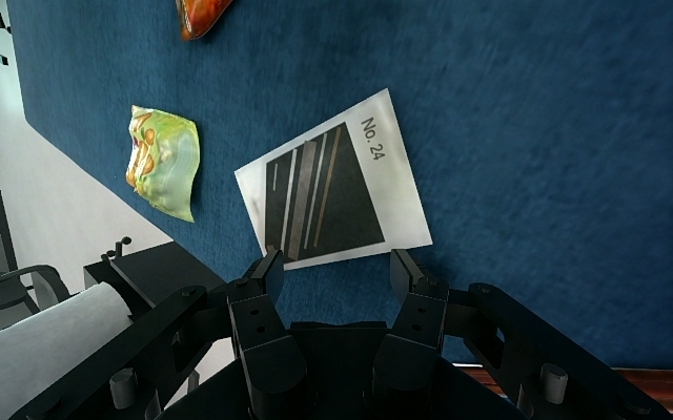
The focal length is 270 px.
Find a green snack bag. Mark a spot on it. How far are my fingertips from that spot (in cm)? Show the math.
Where the fingertips would meet: at (337, 266), depth ≈ 15.3 cm
Green snack bag: at (167, 147), depth ≈ 23.0 cm
Forward = object depth − fingertip depth = 23.0 − 15.3 = 7.7 cm
Right of the fingertips ≈ -14.6 cm
Down from the fingertips ≈ -8.6 cm
Distance = √(forward² + right² + down²) = √(7.7² + (-14.6)² + (-8.6)²) = 18.6 cm
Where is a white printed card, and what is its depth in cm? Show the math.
Position in the image: (352, 174)
Edges: (310, 129), (348, 259)
Apparent size = √((348 − 310)² + (259 − 129)²) = 135 px
Physical size ≈ 9.1 cm
Distance from the camera = focal length × physical size ÷ apparent size = 270 × 9.1 ÷ 135 = 18.2 cm
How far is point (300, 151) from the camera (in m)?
0.183
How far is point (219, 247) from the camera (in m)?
0.256
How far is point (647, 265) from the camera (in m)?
0.111
